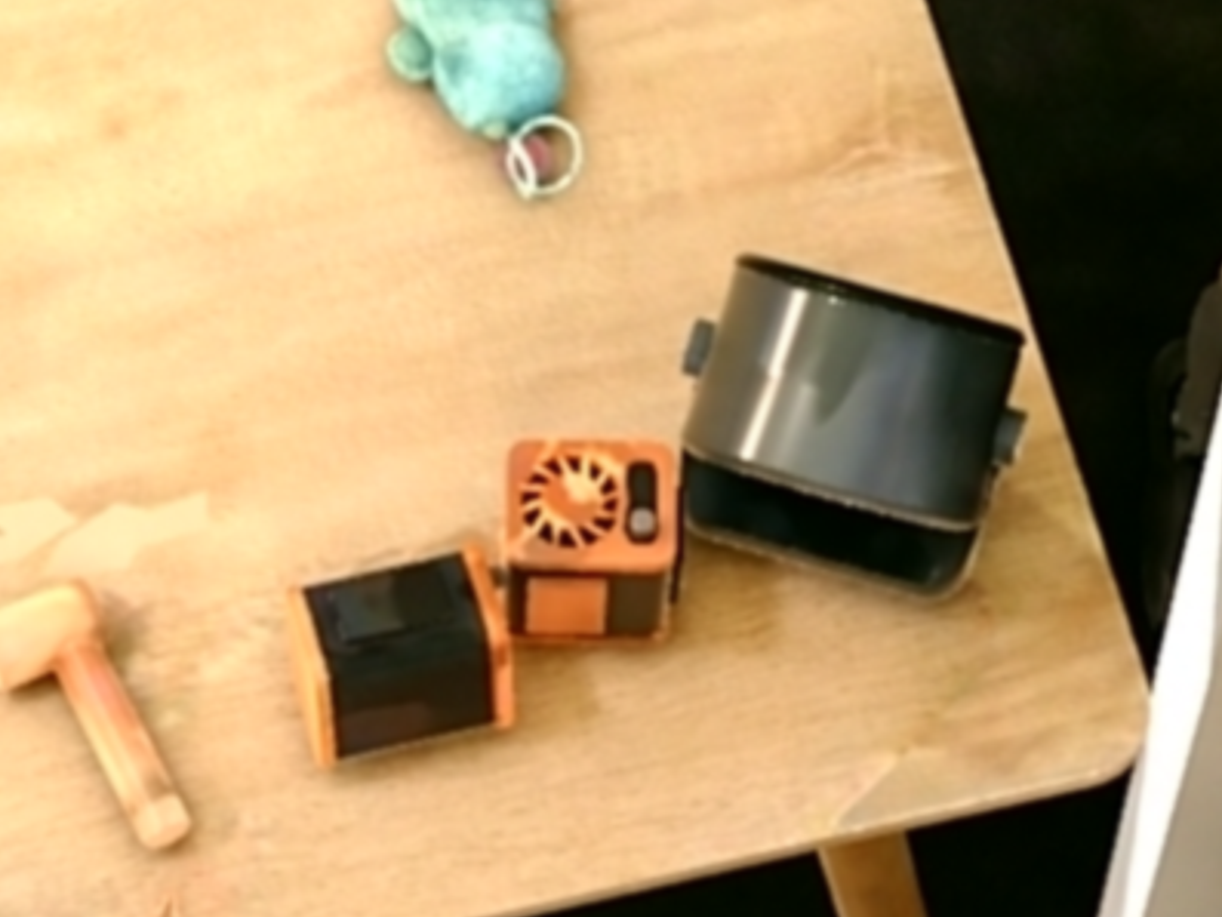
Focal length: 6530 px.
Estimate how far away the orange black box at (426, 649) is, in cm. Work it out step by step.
Physical size ≈ 10.7 cm
Opposite edges: (295, 680), (507, 631)
Size in pixels = √((507 − 295)² + (680 − 631)²) = 218 px
Distance from the camera = focal length × physical size ÷ size in pixels = 6530 × 10.7 ÷ 218 = 320.5 cm
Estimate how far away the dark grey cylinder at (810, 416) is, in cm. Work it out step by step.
Physical size ≈ 15.1 cm
Opposite edges: (693, 383), (1000, 471)
Size in pixels = √((1000 − 693)² + (471 − 383)²) = 319 px
Distance from the camera = focal length × physical size ÷ size in pixels = 6530 × 15.1 ÷ 319 = 309.1 cm
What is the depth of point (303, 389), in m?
3.206
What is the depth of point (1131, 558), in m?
4.023
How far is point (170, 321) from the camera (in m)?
3.220
